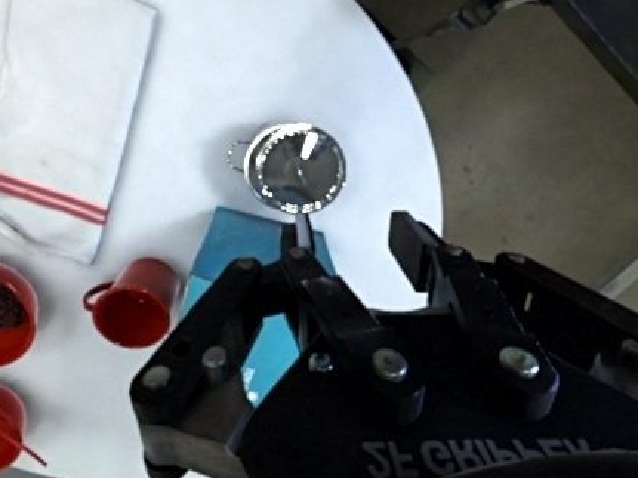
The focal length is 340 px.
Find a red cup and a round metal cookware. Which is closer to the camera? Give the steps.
Red cup: at (116, 318), depth ≈ 43.7 cm
Round metal cookware: at (298, 153), depth ≈ 35.9 cm
Compare the depths: 35.9 < 43.7
Answer: round metal cookware
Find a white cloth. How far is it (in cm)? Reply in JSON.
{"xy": [101, 39], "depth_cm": 37.0}
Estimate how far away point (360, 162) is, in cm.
43.8
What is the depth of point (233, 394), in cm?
7.6
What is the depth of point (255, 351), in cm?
30.6
